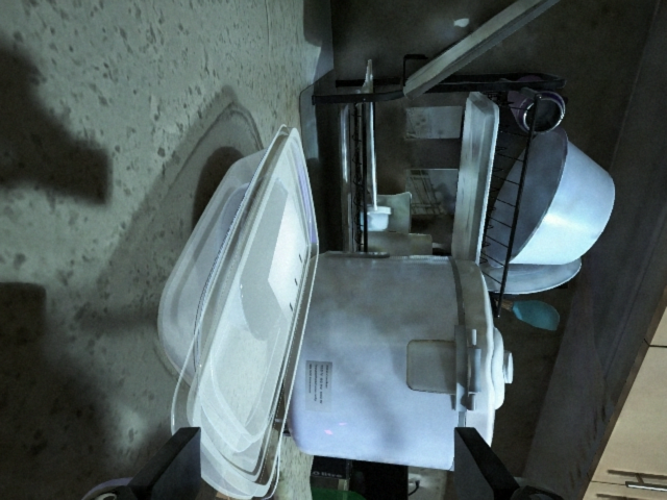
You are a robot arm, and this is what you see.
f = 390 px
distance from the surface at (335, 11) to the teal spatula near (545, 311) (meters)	0.79
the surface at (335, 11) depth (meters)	0.77
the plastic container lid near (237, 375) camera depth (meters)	0.22
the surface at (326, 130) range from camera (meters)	0.74
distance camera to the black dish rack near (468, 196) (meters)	0.71
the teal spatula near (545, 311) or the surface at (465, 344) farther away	teal spatula near (545, 311)
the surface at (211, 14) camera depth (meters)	0.29
